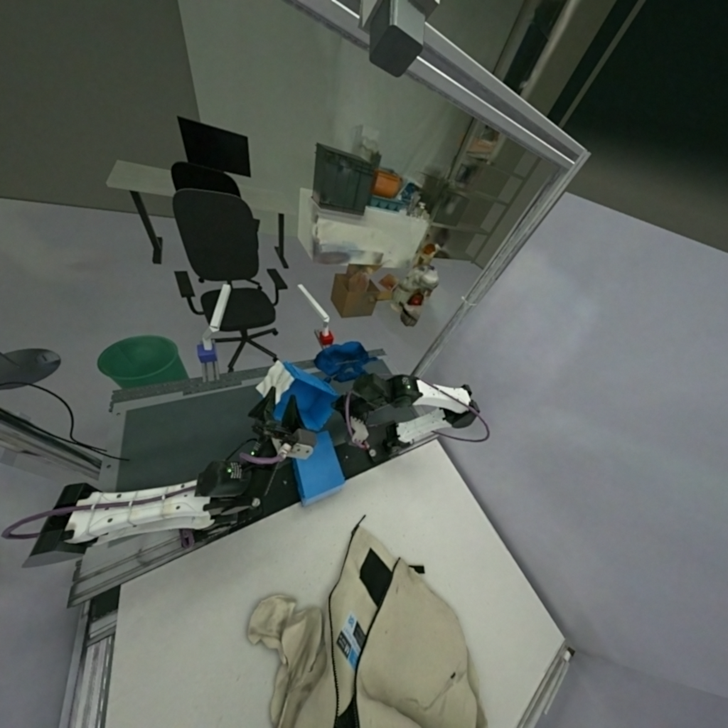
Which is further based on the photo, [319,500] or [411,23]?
[319,500]

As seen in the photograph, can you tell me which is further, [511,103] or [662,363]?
[662,363]

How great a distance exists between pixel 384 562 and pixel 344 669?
231mm

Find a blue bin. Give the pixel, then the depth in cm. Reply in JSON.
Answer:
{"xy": [328, 477], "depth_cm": 71.4}

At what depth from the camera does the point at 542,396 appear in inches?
26.25

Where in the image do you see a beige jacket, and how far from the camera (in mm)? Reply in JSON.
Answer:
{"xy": [365, 667], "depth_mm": 530}

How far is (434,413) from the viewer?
2.446ft

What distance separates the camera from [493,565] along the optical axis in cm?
77.8

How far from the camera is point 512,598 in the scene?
0.732 meters

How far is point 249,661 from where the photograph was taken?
514 millimetres

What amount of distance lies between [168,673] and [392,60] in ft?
3.700

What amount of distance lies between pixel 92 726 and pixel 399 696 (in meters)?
0.631

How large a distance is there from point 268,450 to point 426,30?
26.31 inches

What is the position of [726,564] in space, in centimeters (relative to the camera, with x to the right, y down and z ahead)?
(73.1, 40.4, 43.5)

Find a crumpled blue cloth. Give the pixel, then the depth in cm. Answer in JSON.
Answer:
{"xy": [332, 356], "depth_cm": 114.9}

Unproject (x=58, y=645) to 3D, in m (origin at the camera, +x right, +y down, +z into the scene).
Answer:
(-0.652, 0.602, 0.461)

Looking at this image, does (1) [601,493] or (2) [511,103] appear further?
(1) [601,493]

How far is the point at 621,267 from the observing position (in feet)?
1.621

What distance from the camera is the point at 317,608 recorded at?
1.948ft

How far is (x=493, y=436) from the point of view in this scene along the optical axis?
32.66 inches
